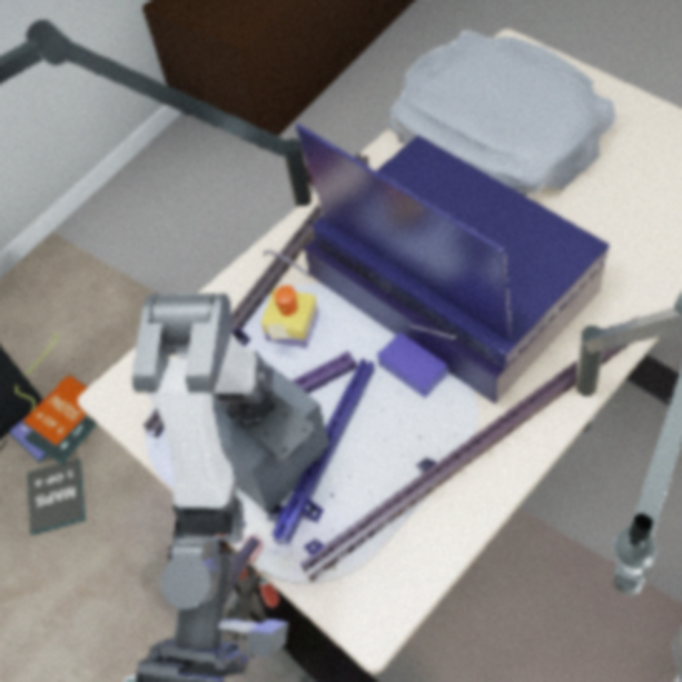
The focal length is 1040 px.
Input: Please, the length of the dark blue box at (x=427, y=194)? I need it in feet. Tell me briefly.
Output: The length of the dark blue box at (x=427, y=194) is about 1.5 feet.
